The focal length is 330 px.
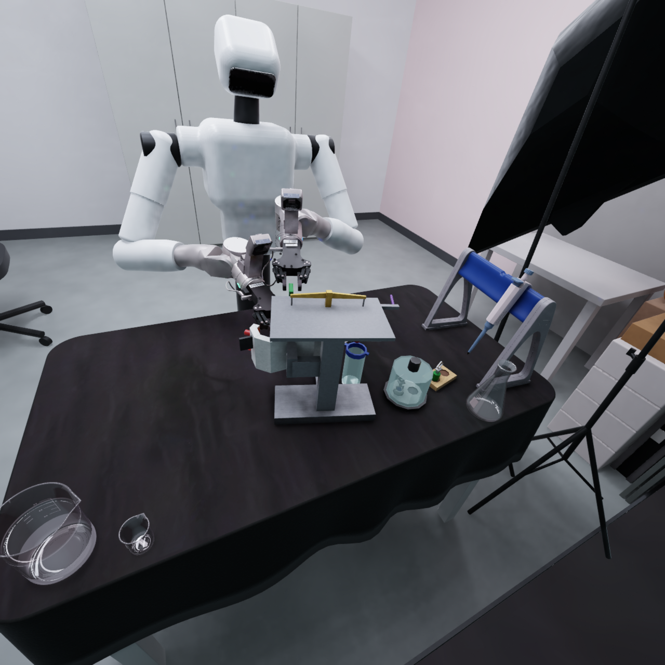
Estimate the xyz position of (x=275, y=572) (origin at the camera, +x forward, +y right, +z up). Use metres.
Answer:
(0.666, -0.115, -0.484)

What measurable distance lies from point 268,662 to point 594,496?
145.2 cm

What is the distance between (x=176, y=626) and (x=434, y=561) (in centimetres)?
86.3

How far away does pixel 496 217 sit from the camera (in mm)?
1441

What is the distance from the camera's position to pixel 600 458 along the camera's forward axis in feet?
5.038

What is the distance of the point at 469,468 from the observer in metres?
0.872

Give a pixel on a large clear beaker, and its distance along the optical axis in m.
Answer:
[66,534], 0.432 m

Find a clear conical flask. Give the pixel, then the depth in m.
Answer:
[495,392], 0.733 m

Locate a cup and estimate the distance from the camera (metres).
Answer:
[353, 376], 0.787 metres

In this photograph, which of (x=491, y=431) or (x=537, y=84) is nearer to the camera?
(x=491, y=431)

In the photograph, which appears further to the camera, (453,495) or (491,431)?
(453,495)

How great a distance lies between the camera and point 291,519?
1.929 feet

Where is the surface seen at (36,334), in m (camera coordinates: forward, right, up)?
(1.833, -1.645, -0.013)

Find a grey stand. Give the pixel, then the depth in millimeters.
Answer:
(314,328), 617 millimeters

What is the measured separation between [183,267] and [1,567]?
68.2 centimetres

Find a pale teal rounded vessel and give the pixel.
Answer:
[411, 383]

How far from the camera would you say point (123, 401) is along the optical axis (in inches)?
28.15

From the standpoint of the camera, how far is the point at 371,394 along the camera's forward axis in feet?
2.629

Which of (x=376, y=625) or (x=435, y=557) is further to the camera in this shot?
(x=435, y=557)

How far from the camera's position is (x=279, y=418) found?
2.270 ft

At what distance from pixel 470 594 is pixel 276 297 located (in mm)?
1213

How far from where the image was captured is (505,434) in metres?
0.823

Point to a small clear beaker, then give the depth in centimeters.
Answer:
[136,529], 50.4 centimeters
